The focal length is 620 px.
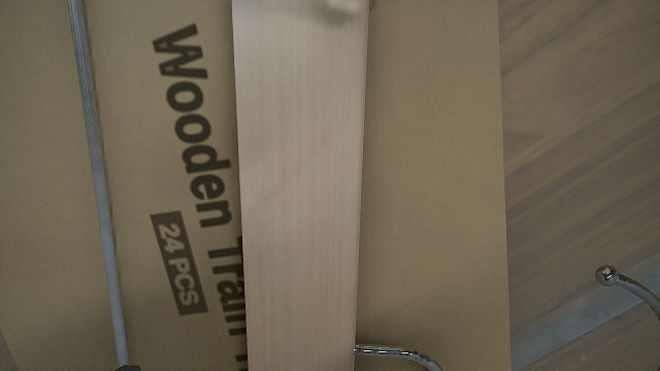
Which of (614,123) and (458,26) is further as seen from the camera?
(614,123)

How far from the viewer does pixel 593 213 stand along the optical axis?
230 mm

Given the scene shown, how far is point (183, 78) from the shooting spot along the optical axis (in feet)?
0.470

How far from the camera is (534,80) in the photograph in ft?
0.688

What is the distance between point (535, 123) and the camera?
0.708 ft

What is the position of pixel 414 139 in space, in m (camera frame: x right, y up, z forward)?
(0.020, 0.011, 0.150)

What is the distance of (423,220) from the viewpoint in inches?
6.26

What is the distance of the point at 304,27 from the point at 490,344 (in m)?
0.105

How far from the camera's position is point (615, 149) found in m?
0.220

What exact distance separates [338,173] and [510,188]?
0.354 ft

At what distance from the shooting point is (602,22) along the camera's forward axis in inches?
7.95

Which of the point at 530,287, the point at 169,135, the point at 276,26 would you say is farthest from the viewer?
the point at 530,287

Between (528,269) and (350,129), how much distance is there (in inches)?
5.34

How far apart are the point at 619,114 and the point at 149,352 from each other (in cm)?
17.3

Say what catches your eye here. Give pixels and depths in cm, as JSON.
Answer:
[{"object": "wooden hanger", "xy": [276, 110], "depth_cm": 13.4}]

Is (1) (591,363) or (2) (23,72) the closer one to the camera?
(2) (23,72)

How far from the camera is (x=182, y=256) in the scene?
6.39 inches

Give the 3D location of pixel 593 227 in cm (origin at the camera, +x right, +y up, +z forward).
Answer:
(10.0, -1.6, 23.3)
